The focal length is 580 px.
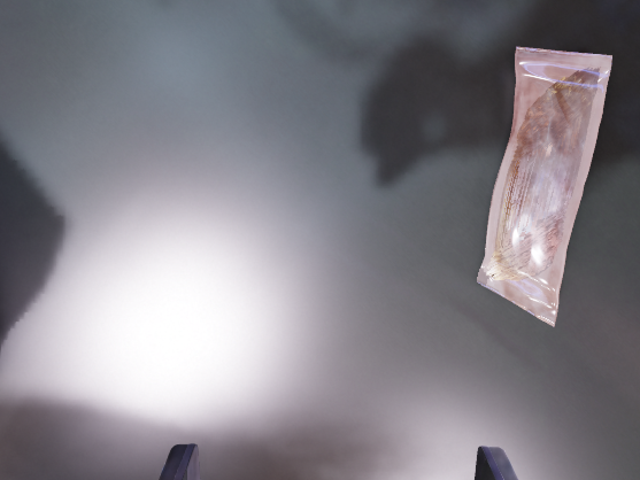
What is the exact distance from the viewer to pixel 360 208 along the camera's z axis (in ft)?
0.975

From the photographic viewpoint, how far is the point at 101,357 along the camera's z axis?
32.1cm

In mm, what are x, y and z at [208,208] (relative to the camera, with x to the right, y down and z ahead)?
(-58, -17, 301)

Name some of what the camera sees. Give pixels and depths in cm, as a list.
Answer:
- wrapped snack bar [552,147]: 26.8 cm

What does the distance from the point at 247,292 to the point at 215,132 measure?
3.36 inches

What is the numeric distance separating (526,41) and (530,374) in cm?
17.2

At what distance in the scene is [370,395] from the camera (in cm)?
31.9

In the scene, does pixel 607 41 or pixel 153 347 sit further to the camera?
pixel 153 347

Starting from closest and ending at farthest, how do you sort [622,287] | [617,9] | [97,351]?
[617,9], [622,287], [97,351]

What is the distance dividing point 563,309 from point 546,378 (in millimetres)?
39

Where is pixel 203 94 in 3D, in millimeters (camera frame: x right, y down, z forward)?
(-58, -73, 289)

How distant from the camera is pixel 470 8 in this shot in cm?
27.4

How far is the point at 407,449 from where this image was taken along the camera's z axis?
0.324 metres

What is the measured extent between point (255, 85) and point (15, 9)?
0.124m

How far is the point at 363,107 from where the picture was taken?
0.286 meters

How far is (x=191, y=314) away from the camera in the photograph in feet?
1.028

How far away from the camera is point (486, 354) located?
0.311 m

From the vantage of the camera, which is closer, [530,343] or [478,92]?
[478,92]
